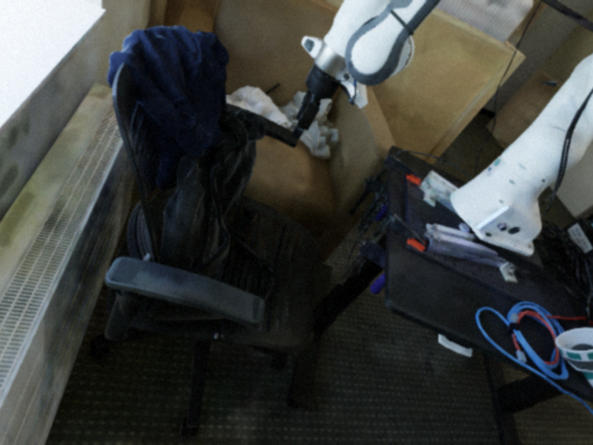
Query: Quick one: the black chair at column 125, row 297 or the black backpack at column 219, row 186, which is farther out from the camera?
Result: The black backpack.
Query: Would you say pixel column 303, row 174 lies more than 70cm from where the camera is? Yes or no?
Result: Yes.
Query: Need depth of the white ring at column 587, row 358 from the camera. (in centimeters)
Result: 65.8cm.
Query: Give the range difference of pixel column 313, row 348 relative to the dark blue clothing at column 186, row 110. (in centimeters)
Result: 59.4cm.
